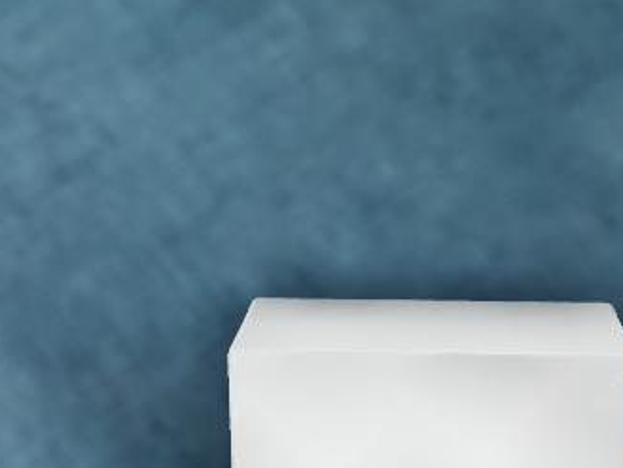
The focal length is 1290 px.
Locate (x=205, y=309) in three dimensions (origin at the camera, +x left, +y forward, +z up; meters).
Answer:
(0.016, 0.202, -0.012)

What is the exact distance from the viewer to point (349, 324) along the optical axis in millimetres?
183

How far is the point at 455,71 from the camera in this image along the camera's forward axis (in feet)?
0.625

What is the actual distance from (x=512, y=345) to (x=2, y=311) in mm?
81

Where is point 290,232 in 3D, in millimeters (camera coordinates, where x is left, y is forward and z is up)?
(3, 198, 0)

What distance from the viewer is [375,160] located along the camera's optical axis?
195 mm

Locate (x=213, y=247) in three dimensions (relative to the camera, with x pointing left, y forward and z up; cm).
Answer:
(1.5, 20.0, -0.2)

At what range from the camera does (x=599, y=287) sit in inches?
7.71

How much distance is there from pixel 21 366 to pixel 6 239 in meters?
0.020

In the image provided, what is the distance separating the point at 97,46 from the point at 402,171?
4.9 cm

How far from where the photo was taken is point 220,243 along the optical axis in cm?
20.0

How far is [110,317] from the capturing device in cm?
20.4

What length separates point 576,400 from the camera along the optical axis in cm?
17.0

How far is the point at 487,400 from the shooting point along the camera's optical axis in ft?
0.563

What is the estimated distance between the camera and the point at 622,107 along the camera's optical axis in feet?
0.621
